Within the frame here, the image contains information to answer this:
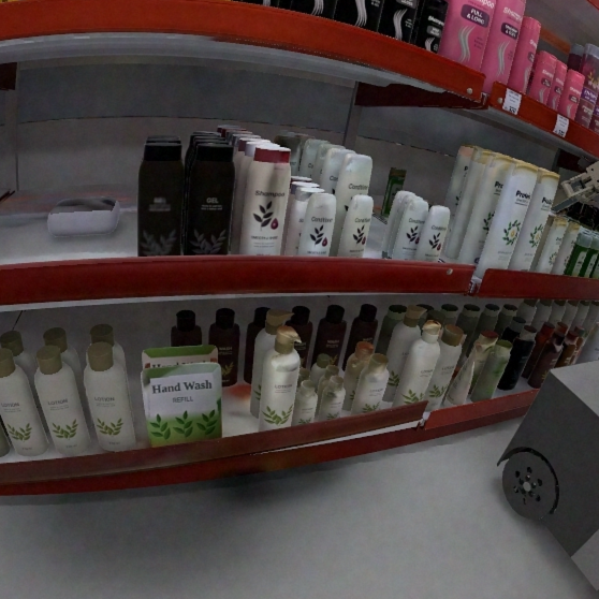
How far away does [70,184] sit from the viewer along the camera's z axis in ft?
2.926

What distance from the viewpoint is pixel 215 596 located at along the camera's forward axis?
487 millimetres

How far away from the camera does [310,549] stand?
0.585m

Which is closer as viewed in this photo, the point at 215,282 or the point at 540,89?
the point at 215,282

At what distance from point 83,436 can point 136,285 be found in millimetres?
293

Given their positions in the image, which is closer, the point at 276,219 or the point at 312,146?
the point at 276,219

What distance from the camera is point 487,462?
802 mm

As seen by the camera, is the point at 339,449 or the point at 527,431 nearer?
the point at 527,431

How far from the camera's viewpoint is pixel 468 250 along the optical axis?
67.6 centimetres

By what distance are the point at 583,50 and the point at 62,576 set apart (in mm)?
1385

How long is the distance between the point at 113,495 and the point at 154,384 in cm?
24.9

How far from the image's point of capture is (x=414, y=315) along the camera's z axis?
2.397 feet

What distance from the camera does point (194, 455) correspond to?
2.031 ft

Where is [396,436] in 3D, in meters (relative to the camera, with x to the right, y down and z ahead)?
(0.200, 0.283, 0.804)

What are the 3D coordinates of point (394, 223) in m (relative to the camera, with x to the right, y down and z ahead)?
(0.152, -0.124, 0.648)

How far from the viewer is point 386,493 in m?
0.708

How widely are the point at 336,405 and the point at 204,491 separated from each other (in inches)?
11.24
